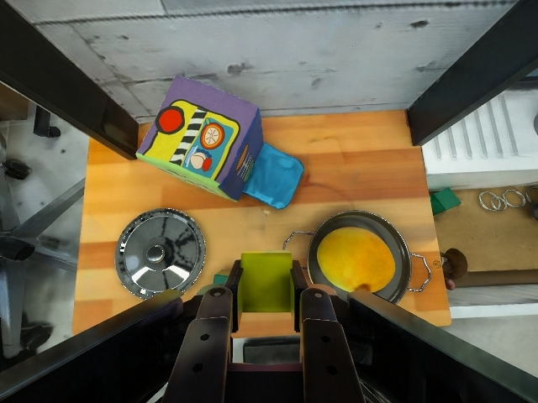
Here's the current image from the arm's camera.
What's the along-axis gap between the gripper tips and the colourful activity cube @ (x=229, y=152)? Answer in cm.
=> 4.0 cm
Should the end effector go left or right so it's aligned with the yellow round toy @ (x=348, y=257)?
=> Right
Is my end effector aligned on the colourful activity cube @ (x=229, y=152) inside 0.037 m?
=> No
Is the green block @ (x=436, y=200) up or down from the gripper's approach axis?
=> Up
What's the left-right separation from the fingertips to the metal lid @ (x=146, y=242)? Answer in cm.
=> Left: 13.2 cm
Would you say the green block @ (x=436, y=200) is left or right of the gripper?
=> Right
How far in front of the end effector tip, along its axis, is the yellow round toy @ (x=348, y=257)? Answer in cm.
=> 4.4 cm
